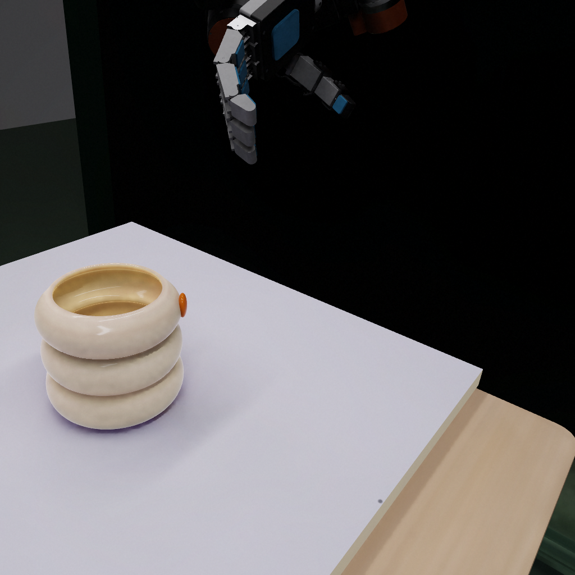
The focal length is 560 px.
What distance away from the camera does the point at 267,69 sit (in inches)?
30.62

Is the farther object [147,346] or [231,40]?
[231,40]

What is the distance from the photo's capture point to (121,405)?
412 millimetres

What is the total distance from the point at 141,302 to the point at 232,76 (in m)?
0.34

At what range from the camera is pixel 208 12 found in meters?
0.96

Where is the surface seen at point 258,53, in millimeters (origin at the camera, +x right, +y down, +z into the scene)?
(-39, -313, 752)

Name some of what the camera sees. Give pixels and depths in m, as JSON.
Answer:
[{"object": "cream ribbed cup", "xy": [123, 382], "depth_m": 0.400}]

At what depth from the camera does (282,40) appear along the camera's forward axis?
29.99 inches

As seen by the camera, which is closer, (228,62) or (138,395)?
(138,395)

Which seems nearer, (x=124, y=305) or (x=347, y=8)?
(x=124, y=305)

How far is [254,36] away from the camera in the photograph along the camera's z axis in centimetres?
72.3

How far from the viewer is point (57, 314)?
0.39m

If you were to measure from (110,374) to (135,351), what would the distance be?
0.02 metres

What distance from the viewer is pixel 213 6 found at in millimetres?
915

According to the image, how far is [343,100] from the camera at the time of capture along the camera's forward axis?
794mm

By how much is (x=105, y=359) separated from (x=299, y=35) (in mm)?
580

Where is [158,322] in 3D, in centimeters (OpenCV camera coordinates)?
(-9.2, 2.5, 40.1)

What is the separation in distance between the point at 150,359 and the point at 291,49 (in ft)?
1.84
